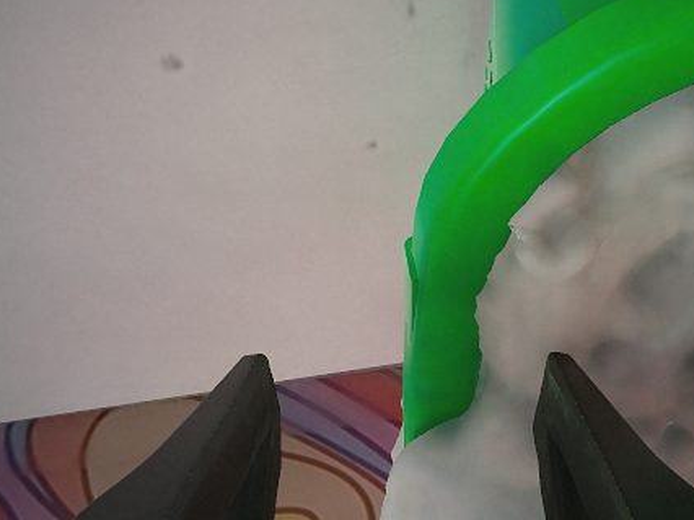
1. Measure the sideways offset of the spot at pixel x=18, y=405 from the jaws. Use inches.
7.4 inches left
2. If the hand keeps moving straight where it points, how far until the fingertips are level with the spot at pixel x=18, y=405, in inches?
Roughly 5.9 inches
